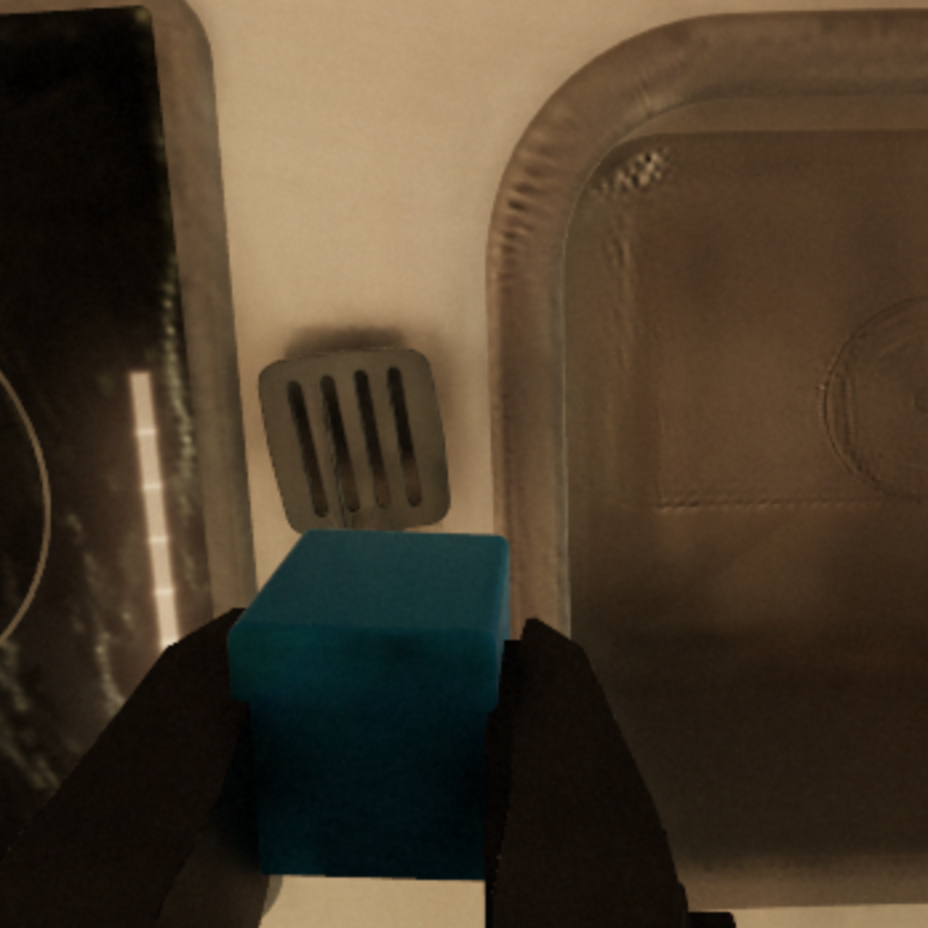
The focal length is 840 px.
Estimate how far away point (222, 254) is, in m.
0.156
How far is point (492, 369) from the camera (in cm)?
16.0
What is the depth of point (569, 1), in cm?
15.0
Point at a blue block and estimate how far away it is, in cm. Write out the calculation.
Position in the image: (420, 638)
Opposite edges: (237, 700), (495, 707)
Apparent size = √((495 - 237)² + (707 - 700)²) = 258 px
Actual size ≈ 2.8 cm
Depth = focal length · actual size / apparent size = 840 · 2.8 / 258 = 9.1 cm
